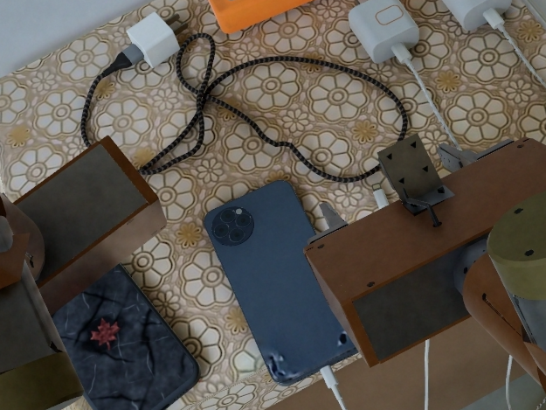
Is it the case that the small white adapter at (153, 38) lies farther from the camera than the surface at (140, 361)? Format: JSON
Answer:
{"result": true}
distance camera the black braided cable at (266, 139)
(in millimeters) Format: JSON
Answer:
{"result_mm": 703}
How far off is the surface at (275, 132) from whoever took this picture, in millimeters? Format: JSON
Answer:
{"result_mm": 722}
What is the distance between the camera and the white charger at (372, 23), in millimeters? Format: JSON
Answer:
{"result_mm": 719}
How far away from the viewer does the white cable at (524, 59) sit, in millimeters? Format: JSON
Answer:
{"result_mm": 699}
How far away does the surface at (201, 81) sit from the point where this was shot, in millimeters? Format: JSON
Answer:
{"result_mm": 756}
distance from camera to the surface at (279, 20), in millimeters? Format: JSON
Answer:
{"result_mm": 771}
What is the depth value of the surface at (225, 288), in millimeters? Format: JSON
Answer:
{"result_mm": 669}
